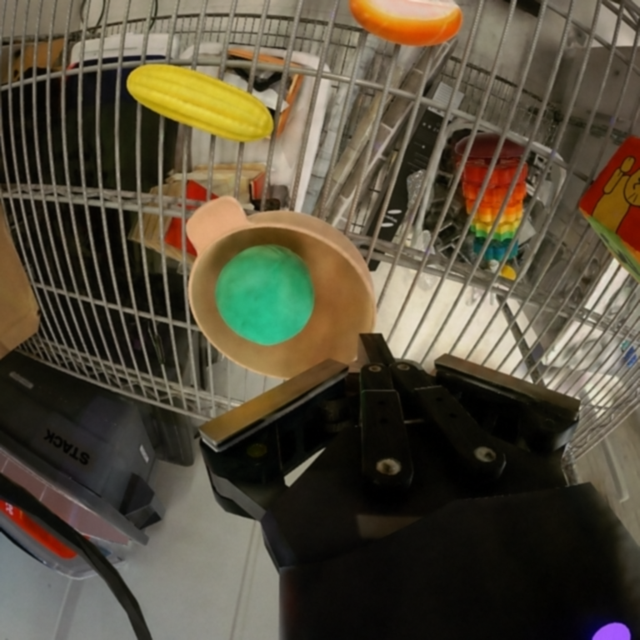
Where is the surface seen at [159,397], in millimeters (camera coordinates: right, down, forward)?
(-212, 103, 391)

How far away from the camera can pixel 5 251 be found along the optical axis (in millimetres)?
237

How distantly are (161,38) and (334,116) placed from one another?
40.2 centimetres

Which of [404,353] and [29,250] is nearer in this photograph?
[404,353]

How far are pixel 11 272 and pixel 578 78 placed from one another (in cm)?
54.5

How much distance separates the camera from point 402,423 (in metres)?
0.085

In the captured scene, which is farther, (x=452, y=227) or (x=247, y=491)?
(x=452, y=227)

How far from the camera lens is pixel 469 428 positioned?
3.17 inches

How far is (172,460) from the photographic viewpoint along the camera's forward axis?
2.645 feet

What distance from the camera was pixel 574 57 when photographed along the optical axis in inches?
19.07

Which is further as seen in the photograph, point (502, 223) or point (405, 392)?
point (502, 223)

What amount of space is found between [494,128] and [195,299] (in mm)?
224

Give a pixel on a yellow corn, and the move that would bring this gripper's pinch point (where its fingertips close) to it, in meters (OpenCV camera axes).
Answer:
(159,92), offset (-0.115, -0.142, -0.035)

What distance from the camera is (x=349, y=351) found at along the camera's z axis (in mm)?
223

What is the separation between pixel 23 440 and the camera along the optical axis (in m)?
0.385

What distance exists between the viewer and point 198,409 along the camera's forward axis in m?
0.385

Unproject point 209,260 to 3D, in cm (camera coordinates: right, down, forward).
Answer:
(-7.3, -3.9, 20.6)

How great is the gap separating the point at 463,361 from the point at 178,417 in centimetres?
67.0
